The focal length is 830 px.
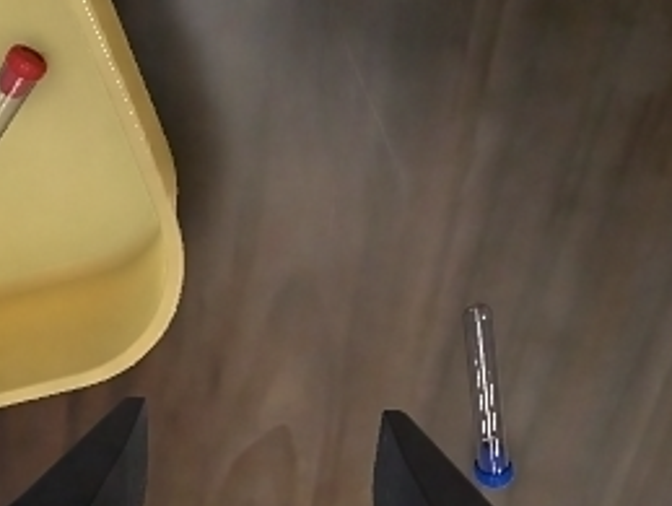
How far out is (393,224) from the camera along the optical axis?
305 millimetres

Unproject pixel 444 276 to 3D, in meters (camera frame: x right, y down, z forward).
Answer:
(0.039, 0.008, 0.315)

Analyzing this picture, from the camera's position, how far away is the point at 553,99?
283mm

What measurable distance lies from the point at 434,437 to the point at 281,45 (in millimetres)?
174

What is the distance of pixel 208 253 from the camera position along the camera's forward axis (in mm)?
309

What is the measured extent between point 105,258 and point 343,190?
0.092m

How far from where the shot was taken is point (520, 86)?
281mm

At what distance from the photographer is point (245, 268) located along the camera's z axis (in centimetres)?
31.3

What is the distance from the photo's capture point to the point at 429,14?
10.59 inches

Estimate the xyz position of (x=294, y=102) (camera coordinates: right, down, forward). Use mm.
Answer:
(-15, -52, 282)

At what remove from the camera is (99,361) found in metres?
0.256

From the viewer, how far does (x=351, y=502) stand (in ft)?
1.205

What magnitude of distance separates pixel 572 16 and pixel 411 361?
14.1 centimetres

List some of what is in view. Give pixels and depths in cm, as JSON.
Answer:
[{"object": "blue capped test tube", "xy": [491, 460], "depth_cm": 34.0}]
